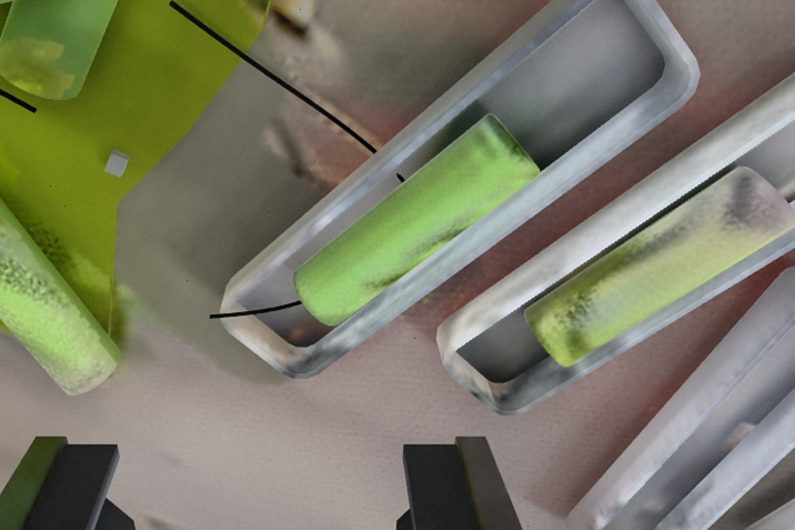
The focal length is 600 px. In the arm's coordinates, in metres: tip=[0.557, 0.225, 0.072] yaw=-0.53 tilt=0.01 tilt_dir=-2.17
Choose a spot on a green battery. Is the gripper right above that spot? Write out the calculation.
Green battery: at (47, 308)
Spot straight below the gripper: (280, 308)
Offset right in the picture ≈ -0.049 m
Offset up in the picture ≈ 0.001 m
Picture right, in the arm's axes = (cos(yaw), sin(yaw)) = (cos(-0.53), sin(-0.53)) = (0.863, -0.506)
Picture up, in the arm's axes = (-sin(yaw), cos(yaw)) = (0.506, 0.863)
Move = offset right * picture right + offset up * picture up = -0.049 * (0.863, -0.506) + 0.001 * (0.506, 0.863) = (-0.042, 0.026) m
Goal = tip + move = (0.557, 0.225) + (-0.042, 0.026) = (0.515, 0.251) m
Length of the move = sqrt((-0.042)^2 + 0.026^2) = 0.049 m
Lined up (within 0.02 m)? 0.049 >= 0.02, so no
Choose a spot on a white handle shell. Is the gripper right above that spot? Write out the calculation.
White handle shell: at (700, 460)
Spot straight below the gripper: (280, 308)
Offset right in the picture ≈ 0.111 m
Offset up in the picture ≈ -0.057 m
Picture right, in the arm's axes = (cos(yaw), sin(yaw)) = (cos(-0.53), sin(-0.53)) = (0.863, -0.506)
Picture up, in the arm's axes = (-sin(yaw), cos(yaw)) = (0.506, 0.863)
Move = offset right * picture right + offset up * picture up = 0.111 * (0.863, -0.506) + (-0.057) * (0.506, 0.863) = (0.067, -0.105) m
Goal = tip + move = (0.557, 0.225) + (0.067, -0.105) = (0.624, 0.120) m
Length of the move = sqrt(0.067^2 + (-0.105)^2) = 0.125 m
Lined up (within 0.02 m)? 0.125 >= 0.02, so no
